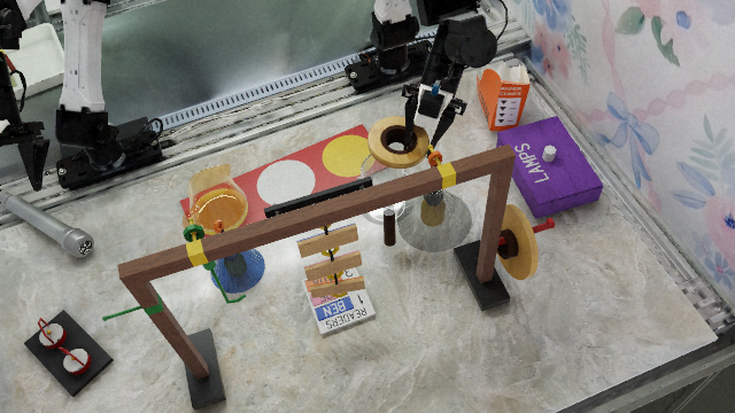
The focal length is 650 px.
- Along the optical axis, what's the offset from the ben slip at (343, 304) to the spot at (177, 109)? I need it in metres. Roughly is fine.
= 0.29
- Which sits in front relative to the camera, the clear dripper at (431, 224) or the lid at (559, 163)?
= clear dripper
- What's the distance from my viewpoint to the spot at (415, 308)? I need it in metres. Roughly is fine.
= 1.09
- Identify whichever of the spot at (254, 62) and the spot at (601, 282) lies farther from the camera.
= spot at (254, 62)
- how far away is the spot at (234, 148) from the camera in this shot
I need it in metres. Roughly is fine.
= 1.33
